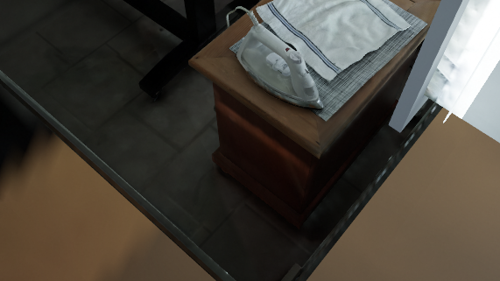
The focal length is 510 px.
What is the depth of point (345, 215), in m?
1.673
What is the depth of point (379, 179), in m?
1.819
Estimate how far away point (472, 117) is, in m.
1.087
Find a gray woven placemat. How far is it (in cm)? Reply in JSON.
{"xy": [330, 99], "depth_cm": 125.5}
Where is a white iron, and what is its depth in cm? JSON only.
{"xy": [285, 85], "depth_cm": 122.0}
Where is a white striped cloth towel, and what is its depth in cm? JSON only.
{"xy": [306, 10], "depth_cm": 141.0}
